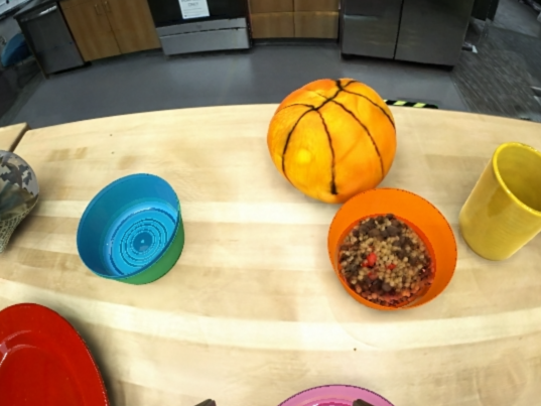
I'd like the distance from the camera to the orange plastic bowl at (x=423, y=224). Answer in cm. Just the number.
29.3
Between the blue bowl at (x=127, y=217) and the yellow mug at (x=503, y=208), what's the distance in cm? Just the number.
39.3
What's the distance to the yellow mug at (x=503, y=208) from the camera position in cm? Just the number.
22.5
